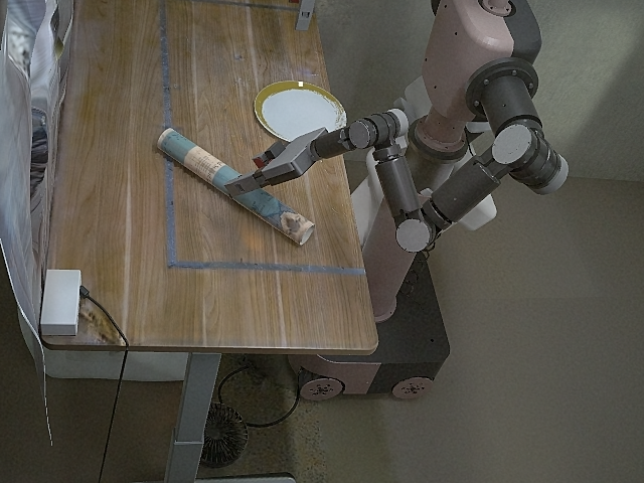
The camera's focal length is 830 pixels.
**Question:** Identify whichever of the white power strip box seen at 55,321 and the surface at 610,310 lies farther from the camera.
**Answer:** The surface at 610,310.

**Question:** What distance is there between the white power strip box seen at 55,321 and the surface at 399,207?
**Answer:** 0.74 m.

**Question:** distance the surface at 59,347 and the surface at 334,232
**Answer:** 0.72 m.

**Question:** Measure the straight-line distance from the surface at 281,59 to the surface at 138,406.
**Answer:** 1.16 m.

**Question:** Quick one: the surface at 334,232 nearer the lens than the surface at 138,406?
**Answer:** Yes.

**Question:** i need the depth for the surface at 399,207
**Answer:** 1.70 m.

**Question:** i need the depth for the surface at 281,59
**Answer:** 2.48 m.

